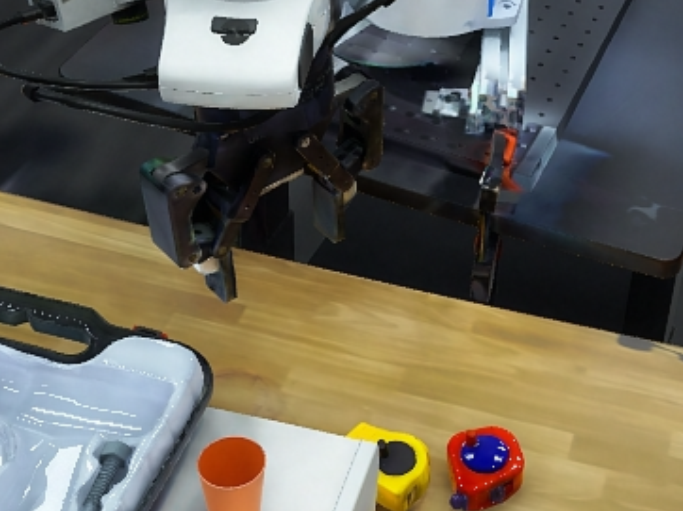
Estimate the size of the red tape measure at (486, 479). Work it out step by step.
Physical size ≈ 6.0 cm
Opposite edges: (484, 428), (488, 509)
Size in the image = √((488 - 484)² + (509 - 428)²) = 81 px
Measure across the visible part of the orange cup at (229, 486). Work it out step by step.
Physical size ≈ 3.6 cm
Opposite edges: (202, 486), (263, 486)
Size in the image = 263 - 202 = 61 px
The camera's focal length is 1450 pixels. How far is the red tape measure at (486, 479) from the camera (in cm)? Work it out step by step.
Depth = focal length × physical size / size in the image = 1450 × 6.0 / 81 = 107.4 cm
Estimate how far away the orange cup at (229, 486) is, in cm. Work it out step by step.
Depth = focal length × physical size / size in the image = 1450 × 3.6 / 61 = 85.6 cm
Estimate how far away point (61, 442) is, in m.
0.891
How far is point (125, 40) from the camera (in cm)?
137.9
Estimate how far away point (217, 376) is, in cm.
113.9
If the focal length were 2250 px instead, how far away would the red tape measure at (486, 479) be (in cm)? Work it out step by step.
Depth = focal length × physical size / size in the image = 2250 × 6.0 / 81 = 166.7 cm
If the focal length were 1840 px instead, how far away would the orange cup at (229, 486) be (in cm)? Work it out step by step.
Depth = focal length × physical size / size in the image = 1840 × 3.6 / 61 = 108.6 cm
